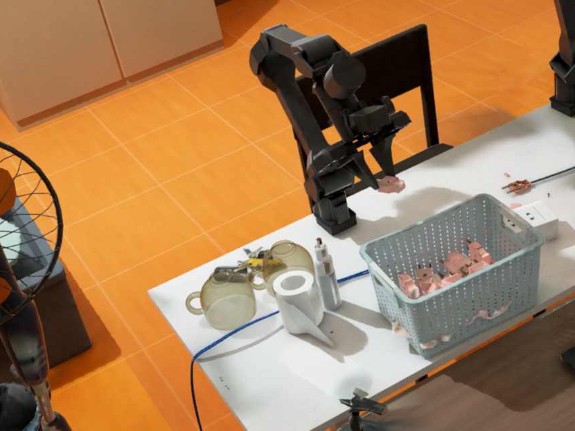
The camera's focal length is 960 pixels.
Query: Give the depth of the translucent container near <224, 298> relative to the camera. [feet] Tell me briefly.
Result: About 5.5 feet from the camera.
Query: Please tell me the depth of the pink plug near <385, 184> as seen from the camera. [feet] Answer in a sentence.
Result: The depth is 5.3 feet.
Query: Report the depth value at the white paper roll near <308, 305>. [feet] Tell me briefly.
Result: Estimated at 5.4 feet.
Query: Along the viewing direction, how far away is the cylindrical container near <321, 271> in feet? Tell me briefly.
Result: About 5.4 feet from the camera.
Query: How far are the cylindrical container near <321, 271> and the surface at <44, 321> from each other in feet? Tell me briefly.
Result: About 4.3 feet apart.
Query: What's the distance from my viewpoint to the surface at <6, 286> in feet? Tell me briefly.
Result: Roughly 5.4 feet from the viewpoint.
